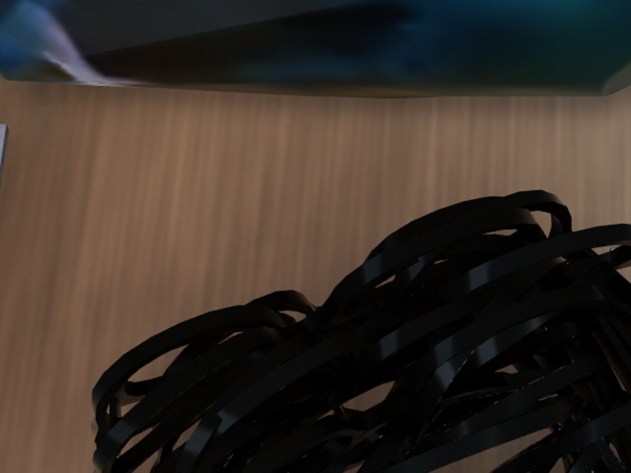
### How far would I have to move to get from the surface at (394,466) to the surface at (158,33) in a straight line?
Around 7.1 in.

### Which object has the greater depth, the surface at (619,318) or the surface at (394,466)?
The surface at (619,318).

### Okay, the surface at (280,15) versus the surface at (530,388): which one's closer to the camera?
The surface at (530,388).

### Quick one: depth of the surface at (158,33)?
Around 16.6 in.

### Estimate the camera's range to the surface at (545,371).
Around 14.3 in.

